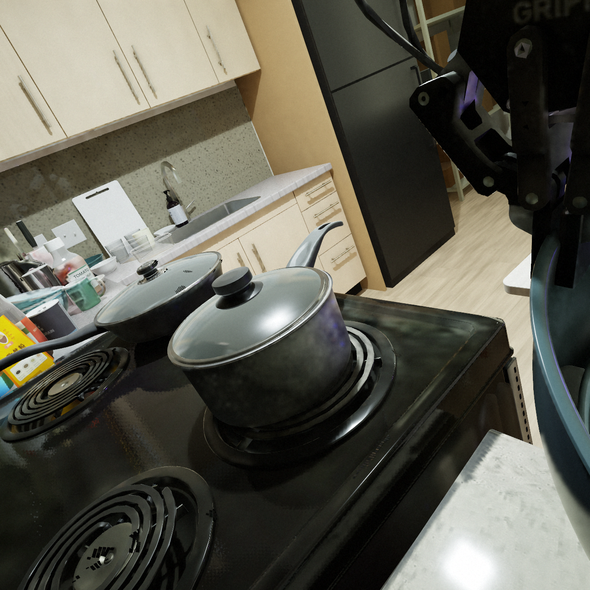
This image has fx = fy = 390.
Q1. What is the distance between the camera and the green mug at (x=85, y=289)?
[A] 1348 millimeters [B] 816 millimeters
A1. [A] 1348 millimeters

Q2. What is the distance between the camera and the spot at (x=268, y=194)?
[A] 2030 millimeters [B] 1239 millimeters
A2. [A] 2030 millimeters

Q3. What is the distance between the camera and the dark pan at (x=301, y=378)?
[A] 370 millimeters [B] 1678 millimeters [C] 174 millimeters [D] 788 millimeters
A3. [A] 370 millimeters

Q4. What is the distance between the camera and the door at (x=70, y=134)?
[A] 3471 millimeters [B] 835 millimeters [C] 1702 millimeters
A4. [C] 1702 millimeters

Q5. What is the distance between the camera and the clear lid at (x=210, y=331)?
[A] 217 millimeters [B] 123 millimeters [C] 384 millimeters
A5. [C] 384 millimeters

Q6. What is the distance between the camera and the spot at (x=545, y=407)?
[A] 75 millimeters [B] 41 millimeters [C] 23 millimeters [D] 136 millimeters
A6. [D] 136 millimeters

